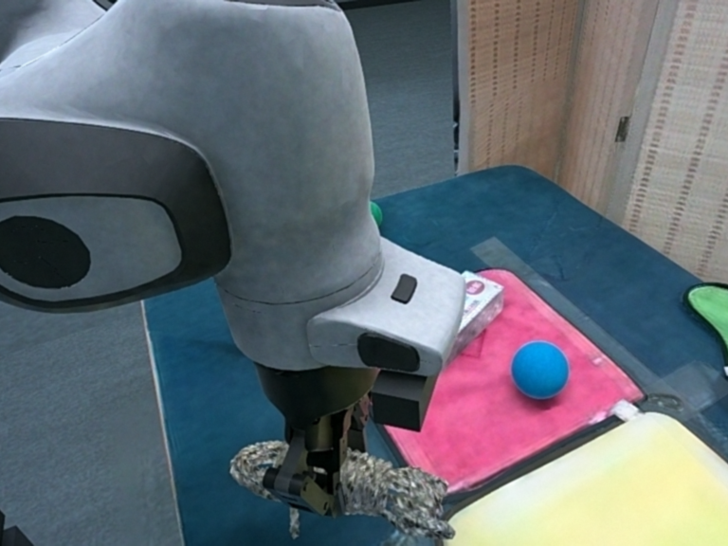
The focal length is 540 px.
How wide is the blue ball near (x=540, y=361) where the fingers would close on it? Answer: 0.061 meters
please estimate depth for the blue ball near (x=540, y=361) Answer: 0.564 meters
